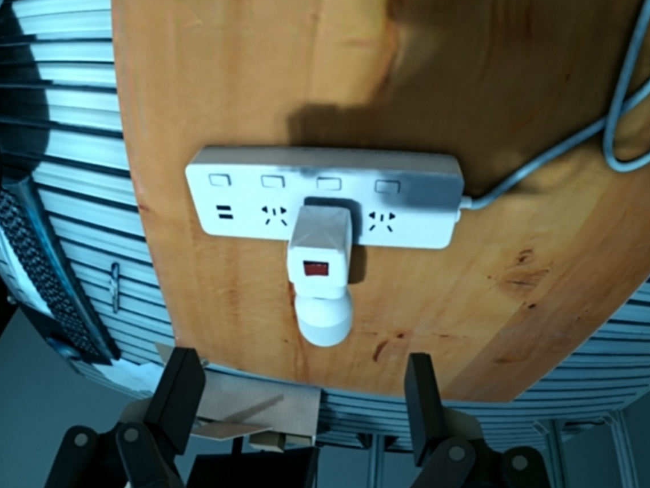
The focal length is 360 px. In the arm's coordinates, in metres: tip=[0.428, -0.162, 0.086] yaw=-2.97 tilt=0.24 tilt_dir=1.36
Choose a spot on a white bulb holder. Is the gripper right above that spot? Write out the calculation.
White bulb holder: pixel (327, 259)
Where the gripper would land: (341, 140)
Gap right in the picture: about -0.002 m
Gap up in the picture: about -0.038 m
Picture right, in the arm's axes = (cos(yaw), sin(yaw)) = (cos(-2.97), sin(-2.97)) = (-0.985, -0.171)
Picture up, in the arm's axes = (-sin(yaw), cos(yaw)) = (0.171, -0.985)
Move = gap right * picture right + gap up * picture up = -0.002 * (-0.985, -0.171) + (-0.038) * (0.171, -0.985) = (-0.005, 0.038) m
Goal = tip + move = (0.428, -0.162) + (-0.005, 0.038) = (0.423, -0.124) m
Distance to move = sqrt((-0.005)^2 + 0.038^2) = 0.038 m
Lined up (within 0.02 m)? 0.038 >= 0.02, so no
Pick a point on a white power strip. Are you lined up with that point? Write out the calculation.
White power strip: pixel (226, 192)
Where the gripper would land: (341, 140)
Gap right in the picture: about -0.087 m
Gap up in the picture: about -0.031 m
Picture right, in the arm's axes = (cos(yaw), sin(yaw)) = (cos(-2.97), sin(-2.97)) = (-0.985, -0.171)
Picture up, in the arm's axes = (-sin(yaw), cos(yaw)) = (0.171, -0.985)
Move = gap right * picture right + gap up * picture up = -0.087 * (-0.985, -0.171) + (-0.031) * (0.171, -0.985) = (0.080, 0.045) m
Goal = tip + move = (0.428, -0.162) + (0.080, 0.045) = (0.508, -0.117) m
Distance to move = sqrt(0.080^2 + 0.045^2) = 0.092 m
Lined up (within 0.02 m)? 0.092 >= 0.02, so no
